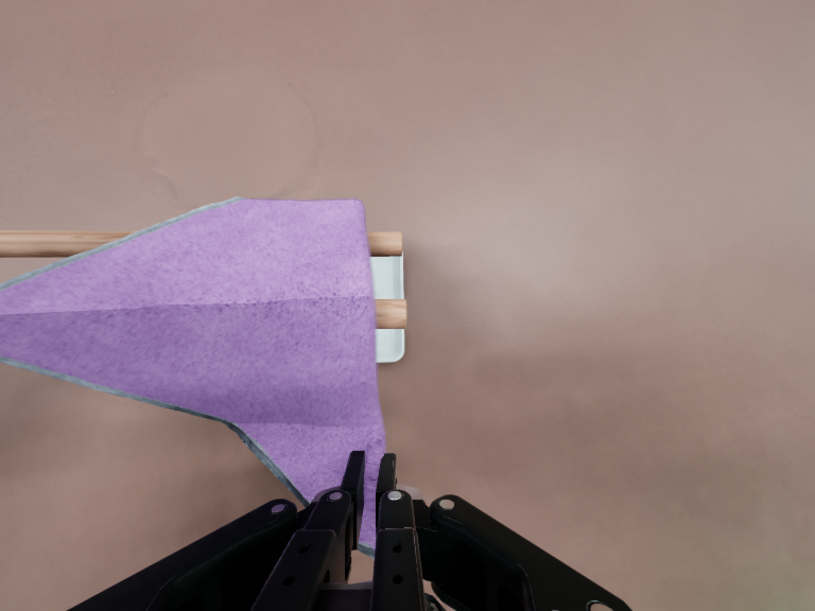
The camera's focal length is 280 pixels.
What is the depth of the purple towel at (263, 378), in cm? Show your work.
True size: about 14.1 cm
Opposite edges: (55, 378), (378, 378)
Apparent size = 378 - 55 = 323 px
Depth = focal length * true size / apparent size = 280 * 14.1 / 323 = 12.2 cm
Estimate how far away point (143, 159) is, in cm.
26.5
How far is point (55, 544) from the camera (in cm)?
24.6
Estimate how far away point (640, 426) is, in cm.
26.6
